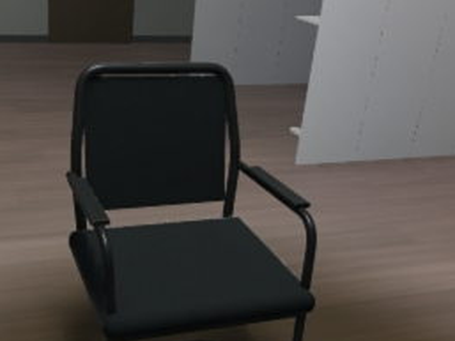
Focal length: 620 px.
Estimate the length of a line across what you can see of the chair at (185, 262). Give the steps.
Actual size ≈ 57.4 cm
Endpoints: (79, 272), (316, 250)
Size in pixels = sqrt((316 - 79)^2 + (272 - 250)^2) = 238 px
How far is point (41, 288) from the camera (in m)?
2.298
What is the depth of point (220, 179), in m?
1.838
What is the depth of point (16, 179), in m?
3.201
